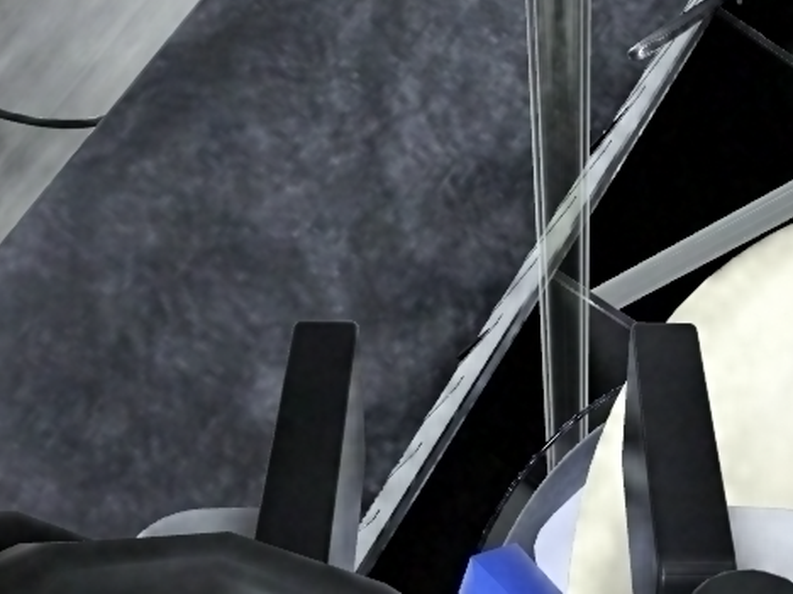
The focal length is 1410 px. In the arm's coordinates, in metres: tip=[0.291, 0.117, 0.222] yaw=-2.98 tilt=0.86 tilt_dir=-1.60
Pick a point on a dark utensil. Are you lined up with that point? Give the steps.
Dark utensil: at (739, 4)
Going straight down, the gripper lands at: (287, 520)
Gap right in the picture ≈ 0.115 m
Gap up in the picture ≈ 0.141 m
Picture right, in the arm's axes = (cos(yaw), sin(yaw)) = (cos(-2.98), sin(-2.98)) = (-0.987, -0.161)
Picture up, in the arm's axes = (-sin(yaw), cos(yaw)) = (0.161, -0.987)
Move = gap right × picture right + gap up × picture up = 0.115 × (-0.987, -0.161) + 0.141 × (0.161, -0.987) = (-0.091, -0.158) m
Goal = tip + move = (0.291, 0.117) + (-0.091, -0.158) = (0.200, -0.041) m
Distance to move = √((-0.091)² + (-0.158)²) = 0.182 m
Lined up (within 0.02 m)? 0.182 ≥ 0.02, so no
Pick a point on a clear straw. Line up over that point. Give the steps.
Clear straw: at (556, 207)
Going straight down, the gripper lands at: (287, 520)
Gap right in the picture ≈ 0.031 m
Gap up in the picture ≈ 0.047 m
Picture right, in the arm's axes = (cos(yaw), sin(yaw)) = (cos(-2.98), sin(-2.98)) = (-0.987, -0.161)
Picture up, in the arm's axes = (-sin(yaw), cos(yaw)) = (0.161, -0.987)
Move = gap right × picture right + gap up × picture up = 0.031 × (-0.987, -0.161) + 0.047 × (0.161, -0.987) = (-0.023, -0.051) m
Goal = tip + move = (0.291, 0.117) + (-0.023, -0.051) = (0.268, 0.066) m
Distance to move = √((-0.023)² + (-0.051)²) = 0.056 m
Lined up before moving (within 0.02 m)? 0.056 ≥ 0.02, so no
